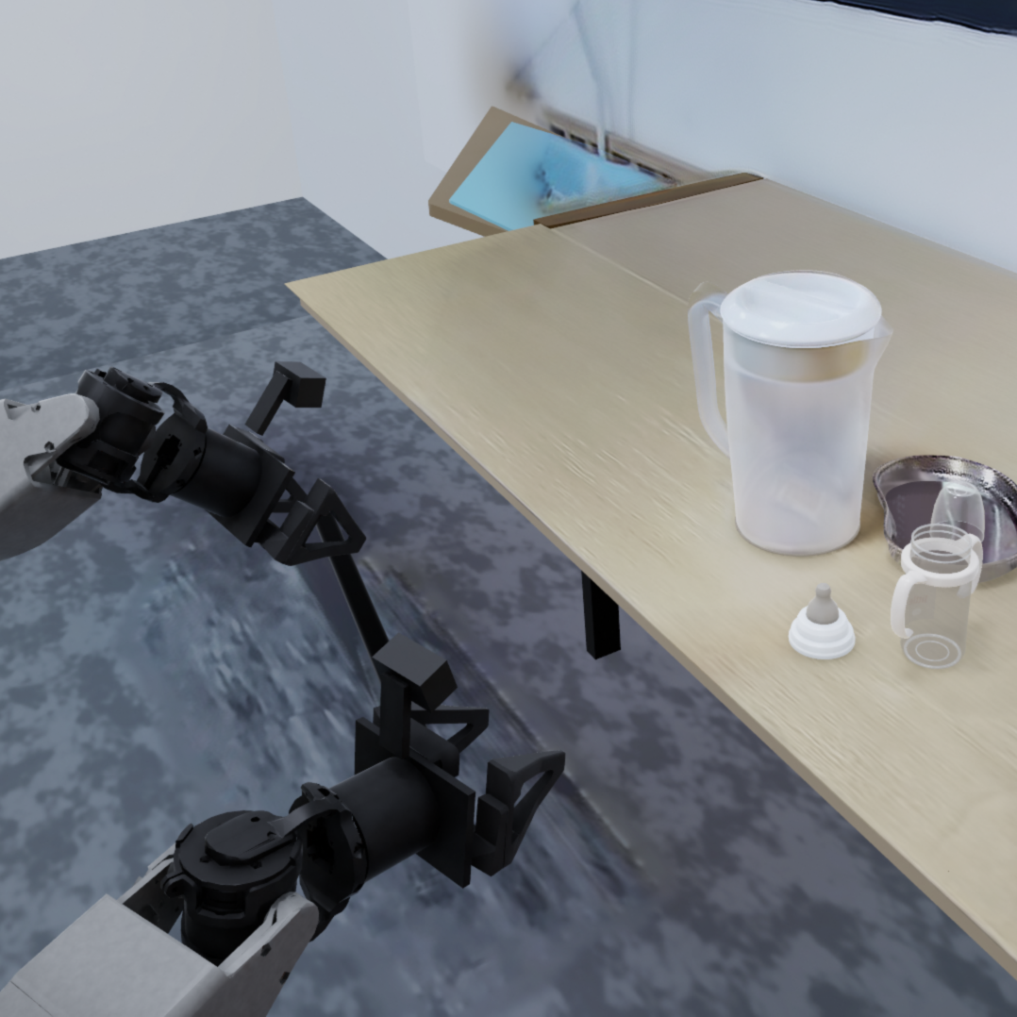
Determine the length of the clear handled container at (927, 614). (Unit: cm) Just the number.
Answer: 10.9
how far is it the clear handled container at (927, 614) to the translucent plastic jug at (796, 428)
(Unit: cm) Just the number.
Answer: 19.1
